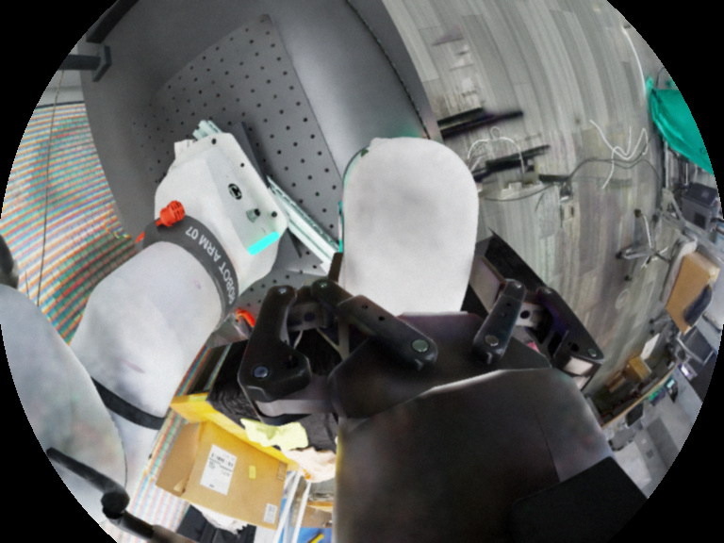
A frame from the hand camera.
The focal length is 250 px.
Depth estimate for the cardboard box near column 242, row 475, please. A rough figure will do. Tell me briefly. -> About 60 centimeters from the camera.
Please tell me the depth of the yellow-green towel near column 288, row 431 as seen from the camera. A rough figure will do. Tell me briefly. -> Estimated at 56 centimeters.
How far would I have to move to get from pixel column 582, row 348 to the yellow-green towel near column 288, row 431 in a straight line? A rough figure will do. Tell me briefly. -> ~68 centimeters
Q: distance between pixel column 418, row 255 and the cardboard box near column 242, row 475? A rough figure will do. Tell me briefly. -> Somewhere around 96 centimeters.
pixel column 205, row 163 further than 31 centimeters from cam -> No.
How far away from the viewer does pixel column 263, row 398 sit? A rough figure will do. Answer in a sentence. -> It's 7 centimeters away.
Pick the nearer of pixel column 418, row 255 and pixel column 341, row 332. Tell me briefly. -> Looks like pixel column 341, row 332.
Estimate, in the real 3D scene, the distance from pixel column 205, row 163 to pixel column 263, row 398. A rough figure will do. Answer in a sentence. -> It's about 26 centimeters.
